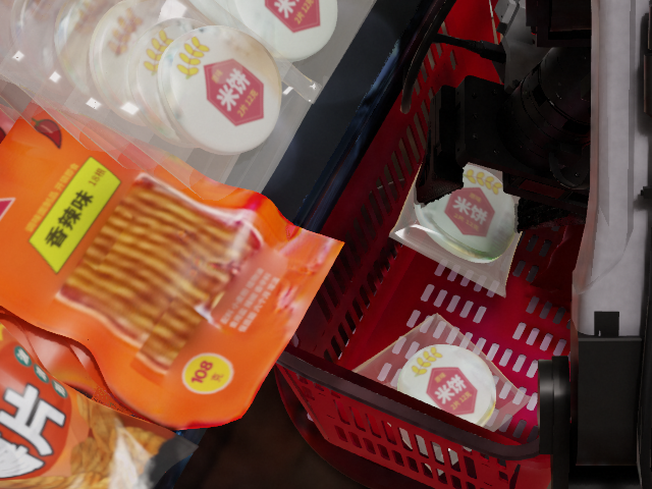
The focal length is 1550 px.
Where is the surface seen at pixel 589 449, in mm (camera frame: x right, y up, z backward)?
(113, -88, -665)

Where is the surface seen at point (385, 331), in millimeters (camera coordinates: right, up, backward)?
(47, -69, -1220)

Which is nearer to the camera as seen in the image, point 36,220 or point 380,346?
point 36,220

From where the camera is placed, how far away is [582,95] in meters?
0.901

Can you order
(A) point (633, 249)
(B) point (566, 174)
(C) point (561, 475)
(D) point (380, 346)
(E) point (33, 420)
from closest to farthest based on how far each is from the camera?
(A) point (633, 249)
(C) point (561, 475)
(E) point (33, 420)
(B) point (566, 174)
(D) point (380, 346)

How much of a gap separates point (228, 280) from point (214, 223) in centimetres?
3.6

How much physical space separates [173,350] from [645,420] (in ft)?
0.965

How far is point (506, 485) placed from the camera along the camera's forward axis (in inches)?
41.48

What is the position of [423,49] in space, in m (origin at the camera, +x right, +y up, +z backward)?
(0.052, 0.105, -0.835)

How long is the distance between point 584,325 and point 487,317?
0.562 metres

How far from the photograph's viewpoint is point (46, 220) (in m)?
0.878

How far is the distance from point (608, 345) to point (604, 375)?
1.3cm

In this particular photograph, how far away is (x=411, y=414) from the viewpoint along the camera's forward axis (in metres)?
0.968

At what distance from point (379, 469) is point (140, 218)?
1.531 ft

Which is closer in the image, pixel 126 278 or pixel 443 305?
pixel 126 278

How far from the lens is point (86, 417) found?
0.777 m

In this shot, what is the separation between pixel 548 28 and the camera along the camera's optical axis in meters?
0.897

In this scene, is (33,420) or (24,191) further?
(24,191)

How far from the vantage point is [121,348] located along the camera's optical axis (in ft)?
2.790

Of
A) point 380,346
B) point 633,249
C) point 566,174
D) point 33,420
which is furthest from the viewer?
point 380,346

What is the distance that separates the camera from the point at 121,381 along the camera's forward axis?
0.846m

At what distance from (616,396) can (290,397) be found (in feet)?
2.221

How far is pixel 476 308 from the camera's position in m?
1.223
